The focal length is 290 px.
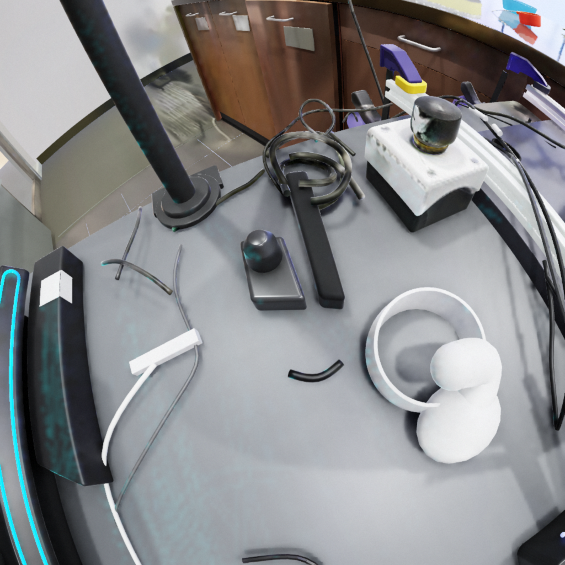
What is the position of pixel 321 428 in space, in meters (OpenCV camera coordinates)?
(0.026, 0.095, 0.174)

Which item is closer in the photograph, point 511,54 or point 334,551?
point 334,551

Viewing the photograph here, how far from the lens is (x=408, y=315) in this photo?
0.199 meters

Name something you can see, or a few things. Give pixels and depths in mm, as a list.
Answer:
- stop button [421,152]: 191 mm
- white headset [469,389]: 135 mm
- dark grey ball mount [260,255]: 190 mm
- black bar [313,233]: 215 mm

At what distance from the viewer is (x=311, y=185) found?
0.767ft

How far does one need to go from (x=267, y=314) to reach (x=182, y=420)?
10.2 centimetres

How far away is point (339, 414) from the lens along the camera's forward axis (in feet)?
0.579

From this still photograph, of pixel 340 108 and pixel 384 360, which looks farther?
pixel 340 108

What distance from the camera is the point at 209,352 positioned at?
0.209 m

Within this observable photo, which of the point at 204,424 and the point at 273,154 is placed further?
the point at 273,154

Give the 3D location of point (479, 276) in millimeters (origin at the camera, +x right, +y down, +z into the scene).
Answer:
(161, -5, 202)

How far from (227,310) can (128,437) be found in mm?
132

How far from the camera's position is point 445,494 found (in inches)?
5.42

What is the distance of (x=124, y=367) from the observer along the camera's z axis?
212 millimetres

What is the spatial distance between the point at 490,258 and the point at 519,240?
0.033m

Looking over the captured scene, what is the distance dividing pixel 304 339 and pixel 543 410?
201 mm

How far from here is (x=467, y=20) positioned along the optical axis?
31.4cm

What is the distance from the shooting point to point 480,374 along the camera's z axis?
4.82 inches
